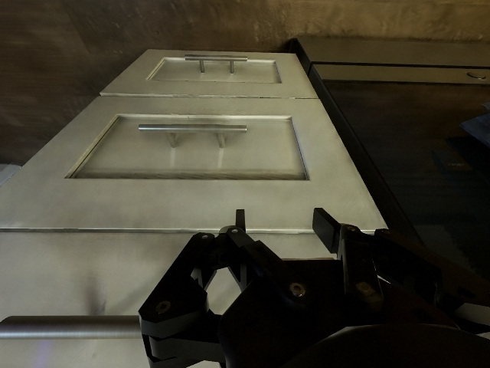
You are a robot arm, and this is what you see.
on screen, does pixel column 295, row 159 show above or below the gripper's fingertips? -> In the shot, pixel column 295, row 159 is above the gripper's fingertips.
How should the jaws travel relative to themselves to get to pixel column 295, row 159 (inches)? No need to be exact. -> You'd move 2 in right, 1 in up and 4 in forward.
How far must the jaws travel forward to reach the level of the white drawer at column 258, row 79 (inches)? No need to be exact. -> 14 in or so.
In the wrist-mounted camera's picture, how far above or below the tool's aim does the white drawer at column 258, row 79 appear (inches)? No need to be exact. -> Shift 8 in up to line up.
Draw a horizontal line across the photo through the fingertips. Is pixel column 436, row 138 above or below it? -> In the photo, pixel column 436, row 138 is above the fingertips.
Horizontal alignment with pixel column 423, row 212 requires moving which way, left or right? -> Confirmed: right.
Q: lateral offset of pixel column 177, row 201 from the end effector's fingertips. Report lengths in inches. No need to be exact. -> Roughly 4 in left for pixel column 177, row 201.
